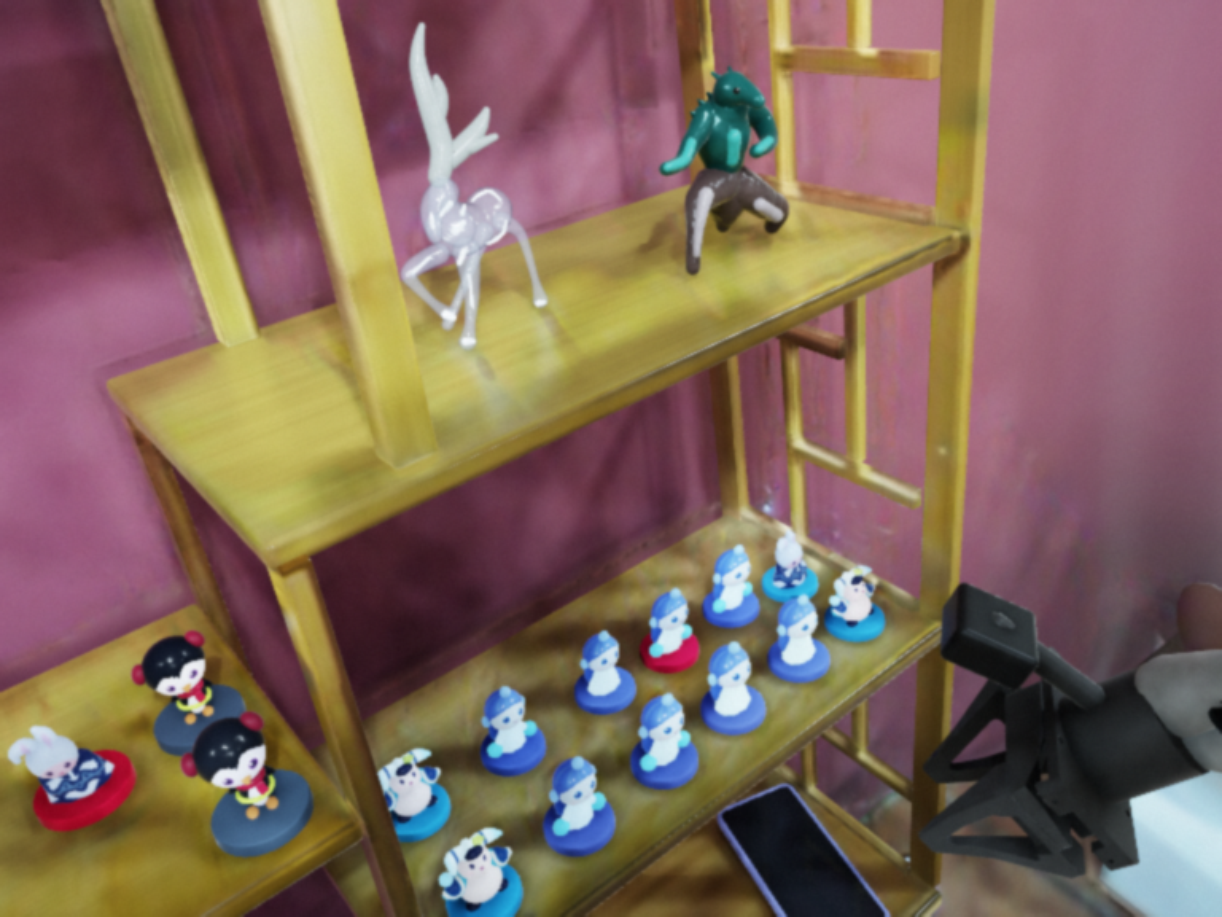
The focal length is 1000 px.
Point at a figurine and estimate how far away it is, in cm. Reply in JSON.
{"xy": [108, 777], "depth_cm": 48.5}
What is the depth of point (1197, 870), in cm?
117.2
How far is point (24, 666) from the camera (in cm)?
61.9
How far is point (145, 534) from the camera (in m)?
0.638
